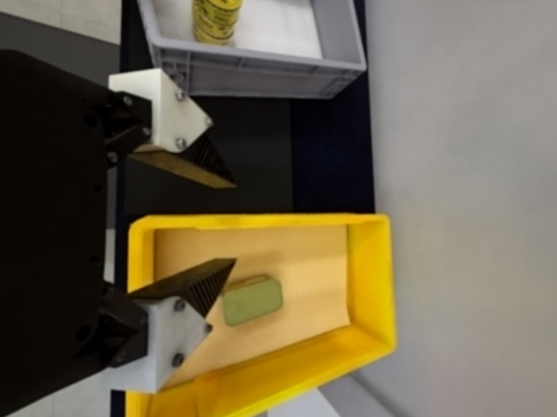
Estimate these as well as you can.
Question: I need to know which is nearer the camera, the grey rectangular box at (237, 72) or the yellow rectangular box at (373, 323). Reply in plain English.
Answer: The grey rectangular box is closest.

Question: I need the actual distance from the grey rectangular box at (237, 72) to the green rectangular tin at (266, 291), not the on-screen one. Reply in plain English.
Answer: About 38.6cm.

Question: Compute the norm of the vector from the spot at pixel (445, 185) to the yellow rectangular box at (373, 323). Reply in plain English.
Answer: Somewhere around 35.3cm.

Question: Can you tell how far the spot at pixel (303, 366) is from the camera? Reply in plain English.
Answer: 34.8cm or so.

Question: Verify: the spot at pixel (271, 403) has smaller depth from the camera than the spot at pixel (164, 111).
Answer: No.

